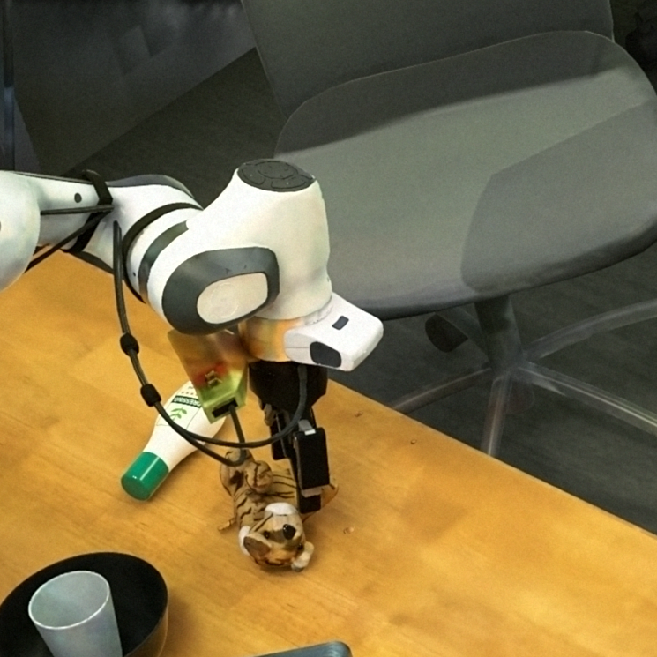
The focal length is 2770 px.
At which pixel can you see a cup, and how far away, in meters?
[91, 628], 2.508 meters

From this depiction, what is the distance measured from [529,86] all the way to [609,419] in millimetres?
552

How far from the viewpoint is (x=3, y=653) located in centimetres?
255.7

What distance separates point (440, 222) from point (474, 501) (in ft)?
2.609

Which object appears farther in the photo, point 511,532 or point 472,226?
point 472,226

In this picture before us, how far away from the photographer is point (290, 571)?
2.627 meters

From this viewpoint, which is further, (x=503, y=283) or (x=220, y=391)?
(x=503, y=283)

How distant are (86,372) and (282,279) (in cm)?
53.9

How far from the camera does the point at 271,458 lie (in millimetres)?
2772

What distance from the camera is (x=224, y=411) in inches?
98.47

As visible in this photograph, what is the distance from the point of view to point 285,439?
2.592m

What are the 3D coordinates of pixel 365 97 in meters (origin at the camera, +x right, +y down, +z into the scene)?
(0.049, -0.303, 3.647)

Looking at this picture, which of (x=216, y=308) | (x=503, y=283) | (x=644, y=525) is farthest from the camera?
(x=644, y=525)

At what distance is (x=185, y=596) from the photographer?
2.634m

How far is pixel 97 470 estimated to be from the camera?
2824 millimetres

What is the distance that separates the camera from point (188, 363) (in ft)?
8.362

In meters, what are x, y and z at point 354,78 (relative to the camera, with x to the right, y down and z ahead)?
(0.036, -0.337, 3.757)

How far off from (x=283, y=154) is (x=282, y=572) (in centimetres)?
104.9
